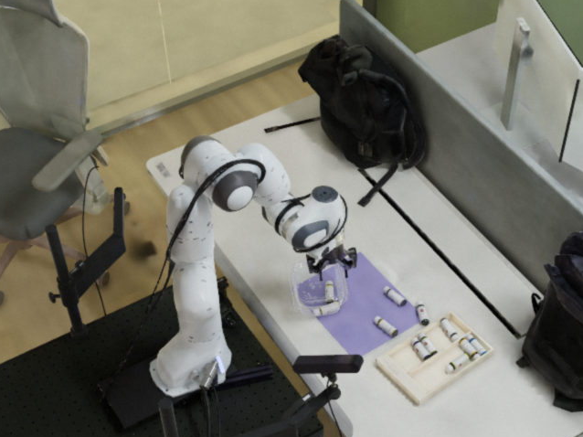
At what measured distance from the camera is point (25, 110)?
161.67 inches

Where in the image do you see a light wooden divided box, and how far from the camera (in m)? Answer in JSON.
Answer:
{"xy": [416, 379], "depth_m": 2.949}

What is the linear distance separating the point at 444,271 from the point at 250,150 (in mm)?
966

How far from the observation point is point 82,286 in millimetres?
2931

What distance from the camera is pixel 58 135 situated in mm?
4230

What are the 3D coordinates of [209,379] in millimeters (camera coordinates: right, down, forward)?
(-214, 422, 2789)

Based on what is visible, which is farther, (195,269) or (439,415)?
(439,415)

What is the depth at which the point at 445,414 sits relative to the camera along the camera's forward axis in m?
2.868

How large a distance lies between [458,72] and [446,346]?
1.293 m

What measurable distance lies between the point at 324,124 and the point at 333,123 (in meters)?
0.068

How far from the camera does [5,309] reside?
13.489 feet

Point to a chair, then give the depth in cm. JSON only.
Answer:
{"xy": [52, 78], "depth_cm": 391.4}

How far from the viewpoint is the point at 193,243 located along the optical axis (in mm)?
2521

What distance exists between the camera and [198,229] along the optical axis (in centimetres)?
249.8

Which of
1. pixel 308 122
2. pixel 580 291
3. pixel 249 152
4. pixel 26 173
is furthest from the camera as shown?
pixel 26 173

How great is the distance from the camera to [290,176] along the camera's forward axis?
11.610ft

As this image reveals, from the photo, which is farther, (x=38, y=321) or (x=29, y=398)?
(x=38, y=321)

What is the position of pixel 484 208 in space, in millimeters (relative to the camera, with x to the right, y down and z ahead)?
(599, -30, 3276)

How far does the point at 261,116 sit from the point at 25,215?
91.9 centimetres
